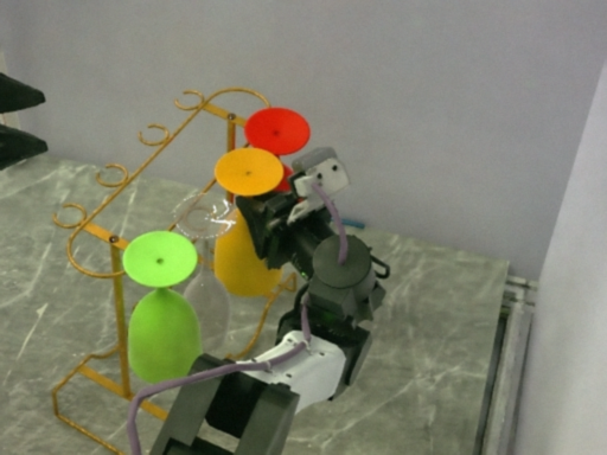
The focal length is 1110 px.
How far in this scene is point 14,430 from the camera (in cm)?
137.3

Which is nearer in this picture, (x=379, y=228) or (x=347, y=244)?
(x=347, y=244)

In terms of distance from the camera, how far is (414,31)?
136.5 cm

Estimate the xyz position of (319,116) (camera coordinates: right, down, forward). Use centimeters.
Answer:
(2.2, -15.1, 151.0)

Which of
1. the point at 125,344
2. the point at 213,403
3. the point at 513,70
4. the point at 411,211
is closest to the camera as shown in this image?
the point at 213,403

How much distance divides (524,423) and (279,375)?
561mm

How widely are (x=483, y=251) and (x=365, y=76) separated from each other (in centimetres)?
33.8

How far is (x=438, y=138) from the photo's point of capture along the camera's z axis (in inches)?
58.13

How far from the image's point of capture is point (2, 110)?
117.9cm

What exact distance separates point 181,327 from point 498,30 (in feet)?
1.71

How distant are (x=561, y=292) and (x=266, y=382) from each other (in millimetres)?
527

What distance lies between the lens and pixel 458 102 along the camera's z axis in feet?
4.67

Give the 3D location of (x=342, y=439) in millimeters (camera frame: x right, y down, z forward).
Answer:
(48, 265, 1386)

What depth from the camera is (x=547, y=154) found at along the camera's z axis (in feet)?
4.74

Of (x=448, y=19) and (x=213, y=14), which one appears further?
(x=213, y=14)

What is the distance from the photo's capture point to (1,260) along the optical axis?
5.128ft

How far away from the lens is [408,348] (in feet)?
4.88
